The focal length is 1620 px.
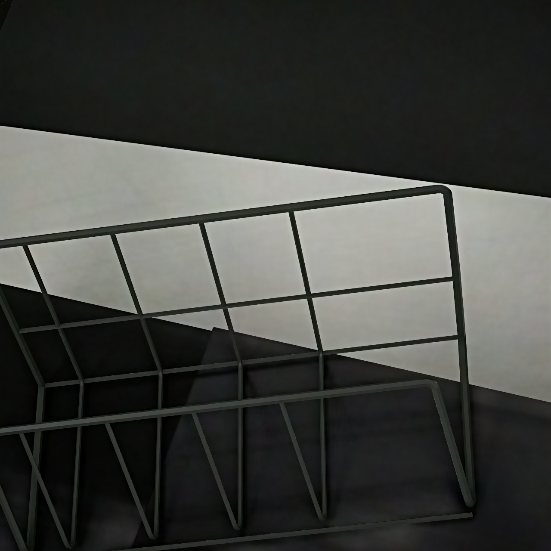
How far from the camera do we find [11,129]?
1.398 m

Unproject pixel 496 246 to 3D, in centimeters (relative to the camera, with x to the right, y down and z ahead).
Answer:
(17.3, -2.3, 127.0)

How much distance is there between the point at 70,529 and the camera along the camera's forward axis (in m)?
0.747

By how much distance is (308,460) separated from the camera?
0.748 meters

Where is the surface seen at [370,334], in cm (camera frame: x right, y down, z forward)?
(7.3, 4.6, 124.7)

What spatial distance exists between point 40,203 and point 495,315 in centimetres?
39.3

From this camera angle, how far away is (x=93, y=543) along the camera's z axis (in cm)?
74.2

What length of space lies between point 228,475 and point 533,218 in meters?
0.591

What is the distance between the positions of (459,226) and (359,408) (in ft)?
1.796

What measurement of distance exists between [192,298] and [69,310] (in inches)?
18.89

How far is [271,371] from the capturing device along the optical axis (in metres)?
0.774

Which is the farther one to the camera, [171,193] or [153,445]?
[171,193]

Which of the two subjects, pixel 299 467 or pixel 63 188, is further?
pixel 63 188

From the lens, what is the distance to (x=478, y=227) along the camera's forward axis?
1281 millimetres

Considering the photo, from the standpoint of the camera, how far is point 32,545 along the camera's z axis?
74.0cm

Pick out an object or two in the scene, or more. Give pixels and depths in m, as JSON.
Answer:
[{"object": "wire basket", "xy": [449, 212], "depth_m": 0.691}]

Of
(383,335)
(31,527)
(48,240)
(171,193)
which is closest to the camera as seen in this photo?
(48,240)

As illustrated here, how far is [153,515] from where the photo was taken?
745mm
